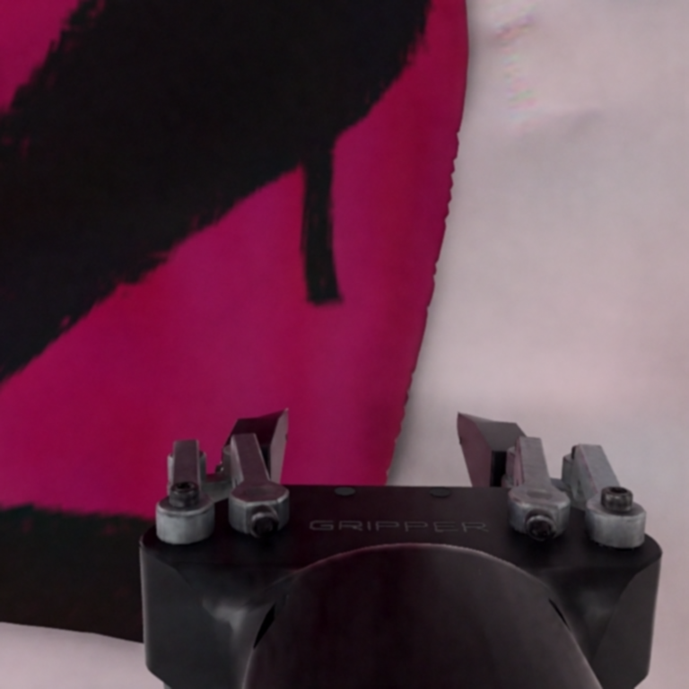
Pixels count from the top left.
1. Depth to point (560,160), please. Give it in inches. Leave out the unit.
13.1
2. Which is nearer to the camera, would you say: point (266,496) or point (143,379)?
point (266,496)
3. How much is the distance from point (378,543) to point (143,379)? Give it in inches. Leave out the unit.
8.5
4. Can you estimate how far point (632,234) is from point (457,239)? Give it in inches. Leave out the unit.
3.4
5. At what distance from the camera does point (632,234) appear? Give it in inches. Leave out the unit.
12.8
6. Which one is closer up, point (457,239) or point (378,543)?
point (378,543)
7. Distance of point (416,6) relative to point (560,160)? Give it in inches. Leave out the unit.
4.3
